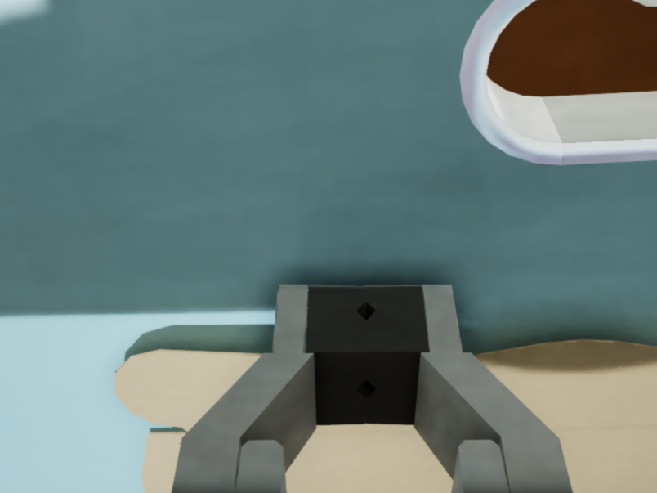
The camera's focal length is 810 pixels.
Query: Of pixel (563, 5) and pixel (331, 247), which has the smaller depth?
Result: Looks like pixel (331, 247).
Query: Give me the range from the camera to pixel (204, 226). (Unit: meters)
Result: 0.137 m, roughly.
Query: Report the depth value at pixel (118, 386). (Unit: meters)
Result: I'd say 0.156 m.
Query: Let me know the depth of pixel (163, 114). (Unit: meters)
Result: Estimated at 0.124 m.
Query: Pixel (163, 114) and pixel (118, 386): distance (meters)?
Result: That's roughly 0.059 m.
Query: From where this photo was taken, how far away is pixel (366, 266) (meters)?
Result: Its depth is about 0.143 m.
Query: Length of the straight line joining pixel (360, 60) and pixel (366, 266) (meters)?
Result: Roughly 0.040 m in a straight line.
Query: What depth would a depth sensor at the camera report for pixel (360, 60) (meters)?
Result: The camera is 0.118 m from pixel (360, 60).
